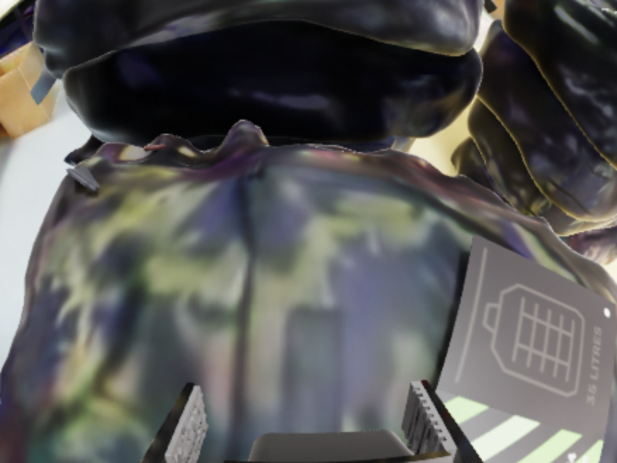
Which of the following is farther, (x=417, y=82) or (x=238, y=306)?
(x=417, y=82)

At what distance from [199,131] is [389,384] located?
0.30m

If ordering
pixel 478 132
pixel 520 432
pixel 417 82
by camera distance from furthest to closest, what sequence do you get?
pixel 478 132 → pixel 417 82 → pixel 520 432

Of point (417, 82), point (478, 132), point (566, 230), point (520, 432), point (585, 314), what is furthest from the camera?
point (478, 132)

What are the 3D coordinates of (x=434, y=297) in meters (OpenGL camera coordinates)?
(0.075, -0.038, -0.190)

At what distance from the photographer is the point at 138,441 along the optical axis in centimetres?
13.7

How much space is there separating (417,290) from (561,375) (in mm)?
108

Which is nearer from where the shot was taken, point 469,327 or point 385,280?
point 469,327

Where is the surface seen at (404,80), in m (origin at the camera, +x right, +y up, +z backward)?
(0.101, 0.158, -0.323)

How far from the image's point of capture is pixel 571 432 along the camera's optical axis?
0.13 metres

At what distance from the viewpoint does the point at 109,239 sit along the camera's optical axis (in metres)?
0.20

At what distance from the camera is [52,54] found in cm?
23.7

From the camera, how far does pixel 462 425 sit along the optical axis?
14.0 cm

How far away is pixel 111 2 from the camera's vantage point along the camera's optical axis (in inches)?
7.58

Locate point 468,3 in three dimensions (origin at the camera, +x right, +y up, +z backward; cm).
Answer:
(15.3, 21.8, -25.0)

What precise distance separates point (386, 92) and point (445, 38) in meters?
0.08

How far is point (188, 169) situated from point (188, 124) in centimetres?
9.4

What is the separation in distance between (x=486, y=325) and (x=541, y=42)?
41.5 centimetres

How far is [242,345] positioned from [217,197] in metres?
0.11

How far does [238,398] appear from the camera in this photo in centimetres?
15.5

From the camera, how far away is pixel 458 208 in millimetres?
248

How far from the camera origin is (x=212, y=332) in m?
0.17

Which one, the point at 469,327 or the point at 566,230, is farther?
the point at 566,230
